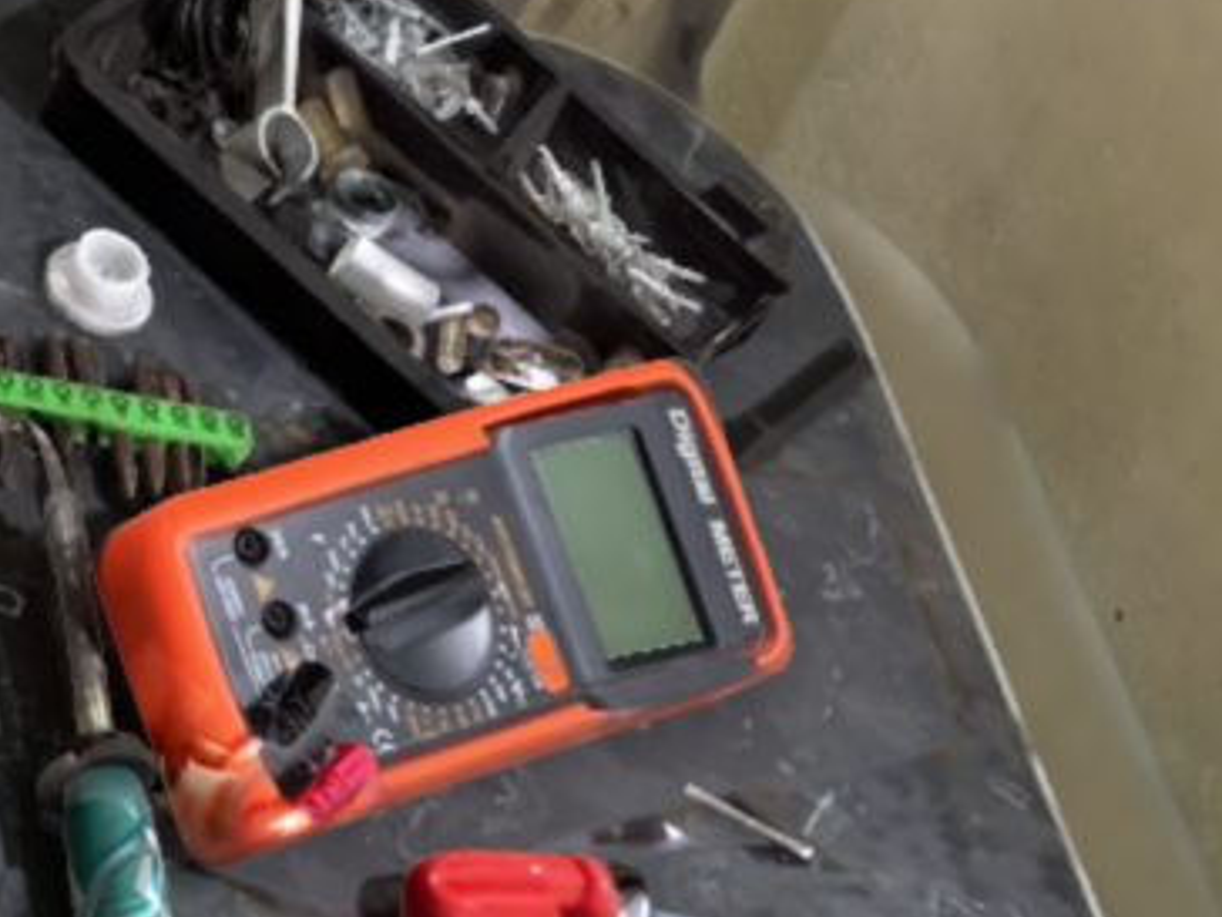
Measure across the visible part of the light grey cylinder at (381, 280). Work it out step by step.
Physical span ≈ 3.4 cm
Endpoints: (339, 253), (441, 318)
Apparent span = sqrt((441 - 339)^2 + (318 - 253)^2) = 121 px
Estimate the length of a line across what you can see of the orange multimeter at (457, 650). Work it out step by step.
Physical span ≈ 9.2 cm
Endpoints: (384, 434), (497, 768)
Apparent span = sqrt((497 - 384)^2 + (768 - 434)^2) = 353 px
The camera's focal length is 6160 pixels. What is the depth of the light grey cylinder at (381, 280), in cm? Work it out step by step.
Distance = focal length * physical span / apparent span = 6160 * 3.4 / 121 = 173.1 cm
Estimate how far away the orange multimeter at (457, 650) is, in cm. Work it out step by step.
Distance = focal length * physical span / apparent span = 6160 * 9.2 / 353 = 160.5 cm
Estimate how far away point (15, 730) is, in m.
1.562
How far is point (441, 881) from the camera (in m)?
1.567
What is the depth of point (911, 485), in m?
1.798
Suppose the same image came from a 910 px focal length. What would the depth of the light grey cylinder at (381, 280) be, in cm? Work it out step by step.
Distance = focal length * physical span / apparent span = 910 * 3.4 / 121 = 25.6 cm
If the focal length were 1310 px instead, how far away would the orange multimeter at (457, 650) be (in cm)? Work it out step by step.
Distance = focal length * physical span / apparent span = 1310 * 9.2 / 353 = 34.1 cm
